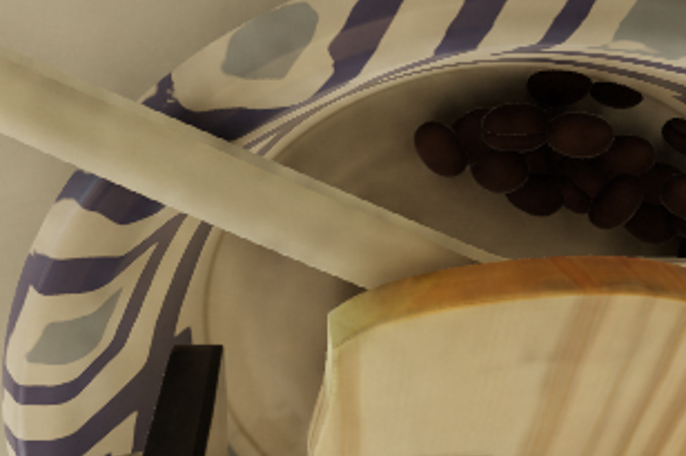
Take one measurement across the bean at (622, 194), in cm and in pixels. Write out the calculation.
Physical size ≈ 1.0 cm
Edge pixels: (596, 227), (638, 175)
Size in the image = √((638 - 596)² + (227 - 175)²) = 67 px
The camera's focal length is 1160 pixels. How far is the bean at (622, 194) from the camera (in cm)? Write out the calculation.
Distance = focal length × physical size / size in the image = 1160 × 1.0 / 67 = 17.3 cm
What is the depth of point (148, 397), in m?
0.188
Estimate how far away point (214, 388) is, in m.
0.143
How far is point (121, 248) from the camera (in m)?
0.154
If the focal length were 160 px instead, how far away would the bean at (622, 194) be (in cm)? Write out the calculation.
Distance = focal length × physical size / size in the image = 160 × 1.0 / 67 = 2.4 cm
